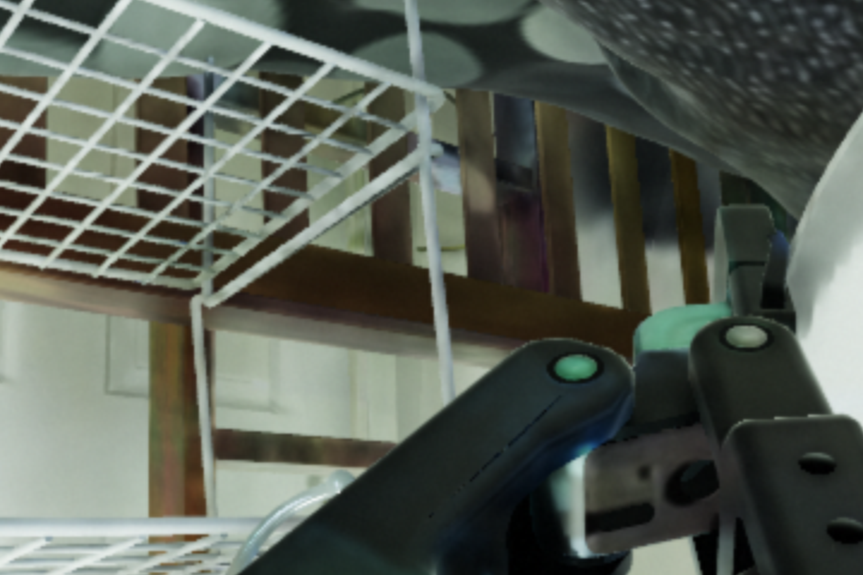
Question: Operator check: the white wire shelf rack located at x=420, y=82 left or right of TCP?
Answer: left

Question: If the hand keeps moving straight where it points, how far until the fingertips are level with the white wire shelf rack located at x=420, y=82 in cm? A rough figure will do. Number only.
Answer: 33

